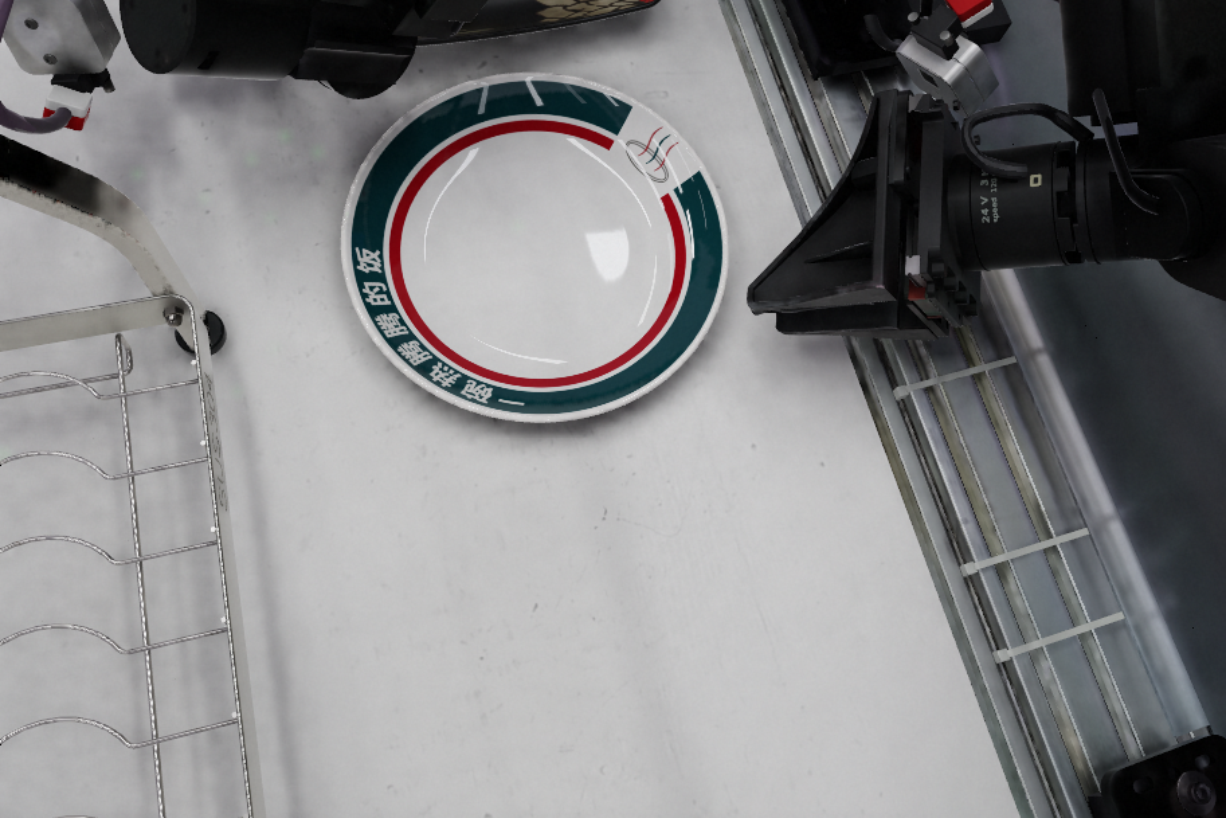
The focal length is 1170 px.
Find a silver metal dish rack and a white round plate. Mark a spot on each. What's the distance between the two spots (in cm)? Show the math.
Silver metal dish rack: at (43, 183), depth ~ 43.3 cm
White round plate: at (537, 196), depth ~ 65.4 cm
Gap in the image plane ~ 15.5 cm
Depth gap = 65.4 - 43.3 = 22.1 cm
Distance = sqrt(gap in the image plane**2 + depth gap**2) = sqrt(15.5**2 + 22.1**2) = 27.0 cm
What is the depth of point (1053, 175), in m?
0.52
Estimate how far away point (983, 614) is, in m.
0.64
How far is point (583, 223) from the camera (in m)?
0.65
